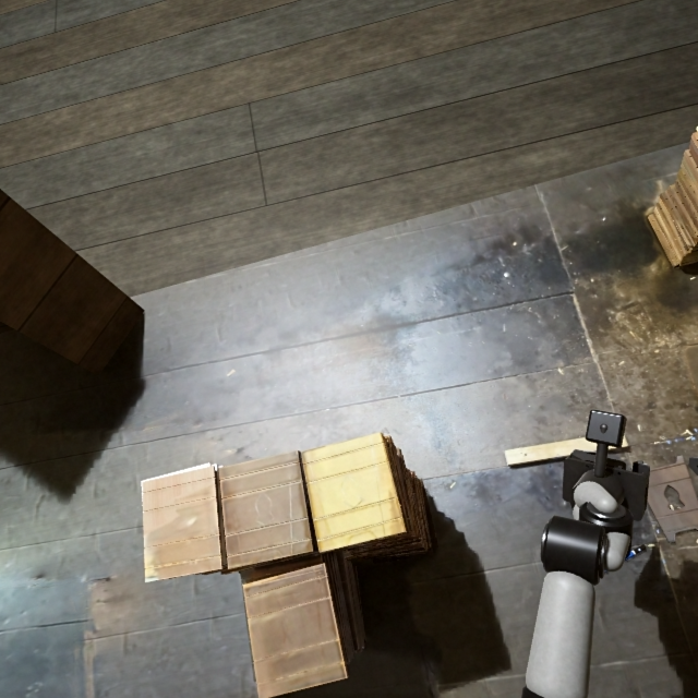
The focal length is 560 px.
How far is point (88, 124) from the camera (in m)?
1.712
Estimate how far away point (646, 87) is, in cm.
136.7
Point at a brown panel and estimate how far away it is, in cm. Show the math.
Location: (277, 608)
Opposite edges: (250, 639), (336, 622)
Apparent size = √((336 − 250)² + (639 − 622)²) = 88 px
True size ≈ 11.6 cm
Depth = focal length × true size / apparent size = 560 × 11.6 / 88 = 73.8 cm
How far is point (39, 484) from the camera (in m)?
1.274
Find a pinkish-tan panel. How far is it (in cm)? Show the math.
Location: (170, 502)
Opposite edges: (176, 474), (184, 575)
Apparent size = √((184 − 176)² + (575 − 474)²) = 101 px
True size ≈ 13.7 cm
Depth = focal length × true size / apparent size = 560 × 13.7 / 101 = 76.0 cm
